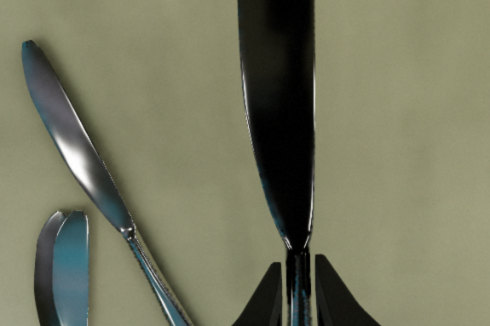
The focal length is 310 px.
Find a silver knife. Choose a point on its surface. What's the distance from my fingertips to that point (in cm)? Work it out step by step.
Where the fingertips would meet: pixel (298, 272), depth: about 10.8 cm
Silver knife: pixel (275, 137), depth: about 8.7 cm
Forward = object depth - fingertip depth = 8.7 - 10.8 = -2.1 cm
Right of the fingertips: about -0.7 cm
Down from the fingertips: about -4.8 cm
Straight-line distance = sqrt(forward^2 + right^2 + down^2) = sqrt((-2.1)^2 + (-0.7)^2 + (-4.8)^2) = 5.3 cm
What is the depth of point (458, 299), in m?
0.197
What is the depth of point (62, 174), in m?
0.168
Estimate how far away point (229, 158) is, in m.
0.164
